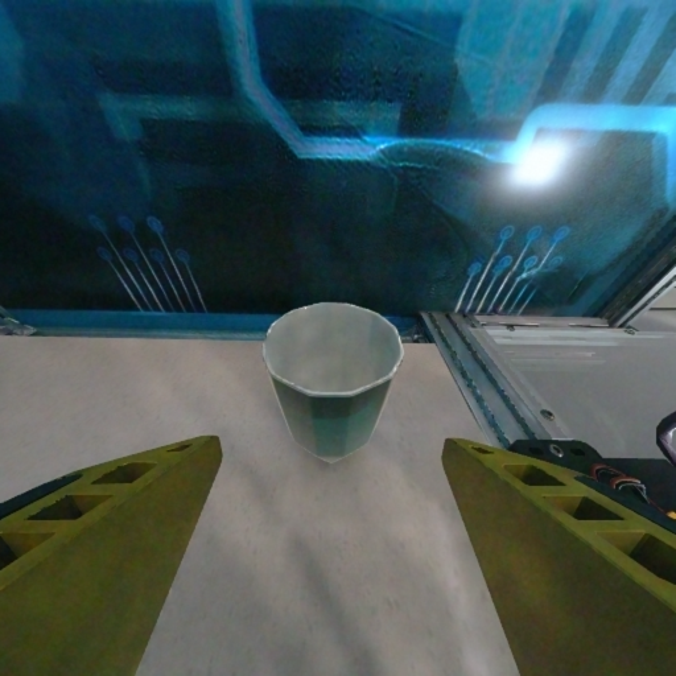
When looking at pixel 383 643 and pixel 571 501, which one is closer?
pixel 571 501

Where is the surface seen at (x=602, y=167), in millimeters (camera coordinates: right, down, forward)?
(298, -193, 238)

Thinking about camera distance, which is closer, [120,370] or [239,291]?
[120,370]

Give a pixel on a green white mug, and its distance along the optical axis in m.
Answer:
[350,383], 0.205 m

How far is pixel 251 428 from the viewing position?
0.660ft

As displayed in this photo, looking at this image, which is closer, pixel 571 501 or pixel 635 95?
pixel 571 501

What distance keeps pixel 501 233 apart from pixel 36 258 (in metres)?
0.653

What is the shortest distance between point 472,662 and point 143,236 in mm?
485

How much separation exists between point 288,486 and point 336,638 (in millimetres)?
79

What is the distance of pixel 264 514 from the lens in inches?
6.02

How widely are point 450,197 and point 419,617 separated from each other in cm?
36.8

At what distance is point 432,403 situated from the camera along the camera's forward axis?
22.7cm

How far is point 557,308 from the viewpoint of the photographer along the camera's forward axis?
0.357 meters

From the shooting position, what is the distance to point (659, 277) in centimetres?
29.0

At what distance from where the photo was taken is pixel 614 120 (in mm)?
214

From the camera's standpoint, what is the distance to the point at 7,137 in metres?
0.223

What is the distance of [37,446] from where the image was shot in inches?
7.27

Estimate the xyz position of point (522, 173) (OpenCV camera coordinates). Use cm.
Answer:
(21.1, -18.8, 24.1)
